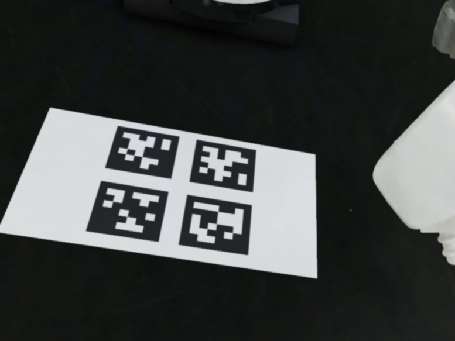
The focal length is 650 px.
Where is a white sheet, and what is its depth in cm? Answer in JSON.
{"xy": [275, 224], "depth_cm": 47.0}
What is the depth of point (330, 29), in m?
0.666
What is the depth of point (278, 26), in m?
0.613
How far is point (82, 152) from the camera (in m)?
0.473
